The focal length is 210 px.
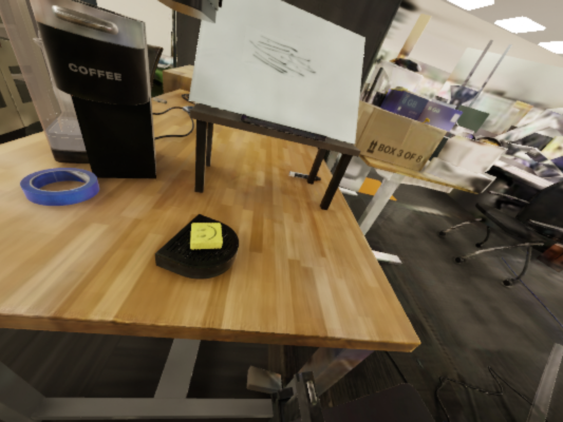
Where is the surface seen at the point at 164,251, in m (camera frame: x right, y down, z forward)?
(-0.185, 0.065, 0.330)

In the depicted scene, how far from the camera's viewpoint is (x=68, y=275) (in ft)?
0.969

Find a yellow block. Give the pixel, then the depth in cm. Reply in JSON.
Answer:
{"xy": [199, 243], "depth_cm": 33.7}

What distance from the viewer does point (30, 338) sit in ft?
2.574

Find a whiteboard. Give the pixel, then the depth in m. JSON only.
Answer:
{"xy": [242, 54], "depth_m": 0.459}

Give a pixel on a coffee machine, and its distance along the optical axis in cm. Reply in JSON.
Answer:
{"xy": [95, 51], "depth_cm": 28.4}

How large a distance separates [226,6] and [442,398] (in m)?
1.687

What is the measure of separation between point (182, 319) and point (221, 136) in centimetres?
78.8

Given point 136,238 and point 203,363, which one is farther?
point 203,363

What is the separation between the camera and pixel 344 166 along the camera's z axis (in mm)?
547

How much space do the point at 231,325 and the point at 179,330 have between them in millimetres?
70

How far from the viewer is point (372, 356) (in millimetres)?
1052

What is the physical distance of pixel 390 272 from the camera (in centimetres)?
160.1

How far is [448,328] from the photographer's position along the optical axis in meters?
1.314

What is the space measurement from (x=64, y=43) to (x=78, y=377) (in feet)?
3.340

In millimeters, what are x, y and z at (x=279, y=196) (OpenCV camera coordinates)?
(-6, -43, 623)

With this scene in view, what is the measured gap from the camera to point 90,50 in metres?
0.282

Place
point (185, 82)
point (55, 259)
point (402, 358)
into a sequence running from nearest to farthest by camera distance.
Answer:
point (55, 259) → point (402, 358) → point (185, 82)

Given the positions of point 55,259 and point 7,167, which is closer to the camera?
point 55,259

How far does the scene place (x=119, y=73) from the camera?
31.2 centimetres

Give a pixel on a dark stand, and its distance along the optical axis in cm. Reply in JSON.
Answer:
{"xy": [213, 116], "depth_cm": 42.3}

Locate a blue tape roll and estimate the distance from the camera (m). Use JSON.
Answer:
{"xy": [36, 179], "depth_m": 0.399}
